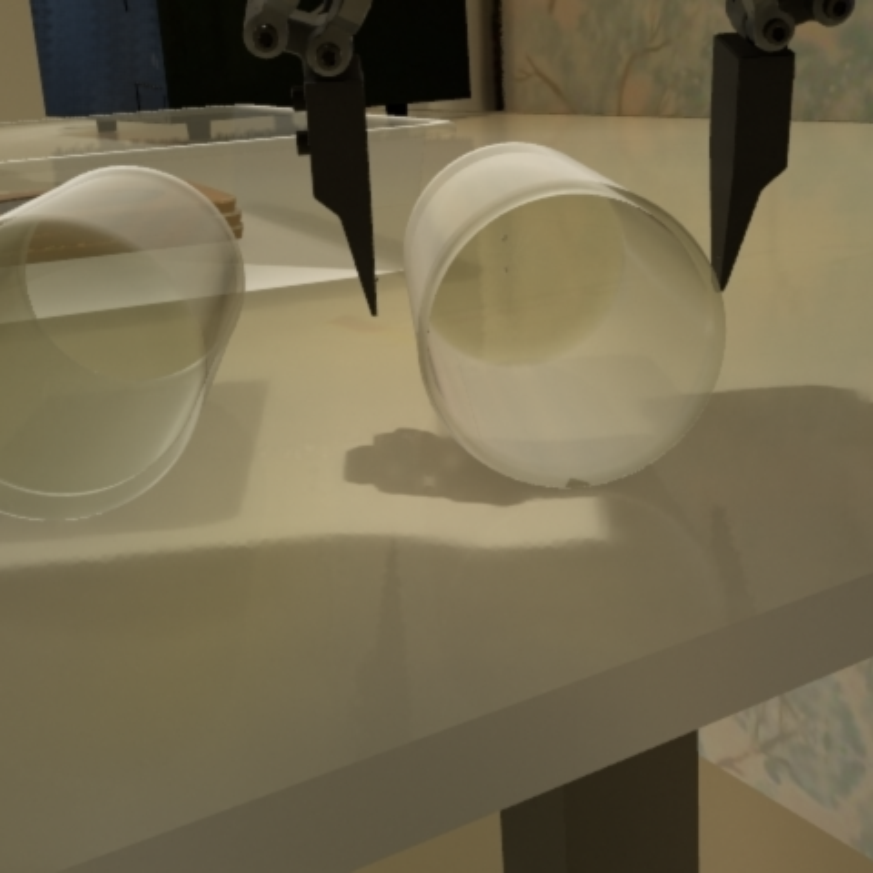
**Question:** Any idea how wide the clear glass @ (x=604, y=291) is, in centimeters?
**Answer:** 6.2 cm.

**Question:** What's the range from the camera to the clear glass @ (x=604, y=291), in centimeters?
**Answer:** 37.7 cm.

